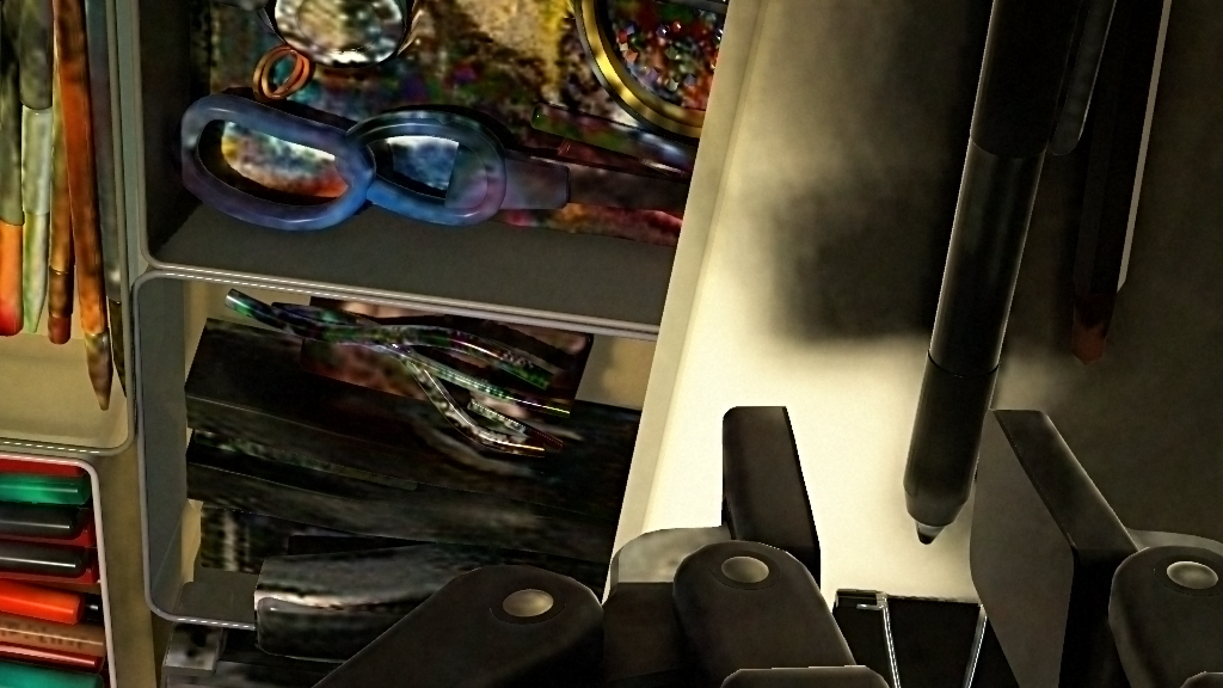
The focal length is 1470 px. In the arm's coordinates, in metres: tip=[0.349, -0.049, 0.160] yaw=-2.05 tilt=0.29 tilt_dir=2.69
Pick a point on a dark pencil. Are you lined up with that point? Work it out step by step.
Dark pencil: at (1111, 249)
Spot straight below the gripper: (806, 146)
Offset right in the image ≈ 0.050 m
Offset up in the image ≈ -0.014 m
Image right, in the arm's axes = (cos(yaw), sin(yaw)) = (cos(-2.05), sin(-2.05)) = (-0.461, -0.887)
Image up, in the arm's axes = (-sin(yaw), cos(yaw)) = (0.887, -0.461)
Move = offset right × image right + offset up × image up = 0.050 × (-0.461, -0.887) + (-0.014) × (0.887, -0.461) = (-0.035, -0.038) m
Target = tip + move = (0.349, -0.049) + (-0.035, -0.038) = (0.314, -0.087) m
Length of the move = √((-0.035)² + (-0.038)²) = 0.052 m
Lined up (within 0.02 m)? 0.052 ≥ 0.02, so no
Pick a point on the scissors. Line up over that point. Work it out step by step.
Scissors: at (483, 177)
Spot straight below the gripper: (806, 146)
Offset right in the image ≈ -0.070 m
Offset up in the image ≈ -0.111 m
Image right, in the arm's axes = (cos(yaw), sin(yaw)) = (cos(-2.05), sin(-2.05)) = (-0.461, -0.887)
Image up, in the arm's axes = (-sin(yaw), cos(yaw)) = (0.887, -0.461)
Move = offset right × image right + offset up × image up = -0.070 × (-0.461, -0.887) + (-0.111) × (0.887, -0.461) = (-0.066, 0.113) m
Target = tip + move = (0.349, -0.049) + (-0.066, 0.113) = (0.283, 0.064) m
Length of the move = √((-0.066)² + 0.113²) = 0.131 m
Lined up already (within 0.02 m)? 0.131 ≥ 0.02, so no
